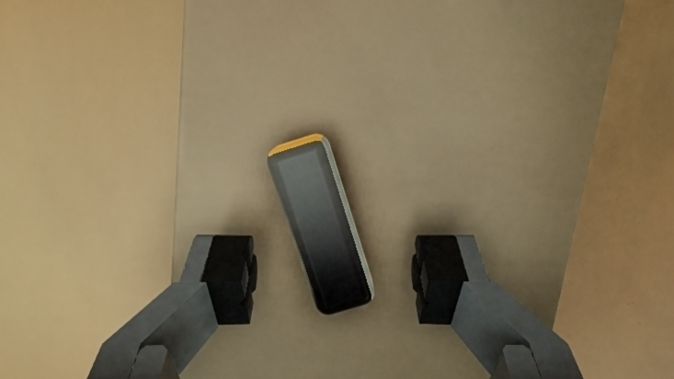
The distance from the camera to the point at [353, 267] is 13 centimetres.
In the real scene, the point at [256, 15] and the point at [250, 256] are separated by 7 centimetres, point to point.
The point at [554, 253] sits 15 centimetres from the camera.
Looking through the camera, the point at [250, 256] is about 12 centimetres away.
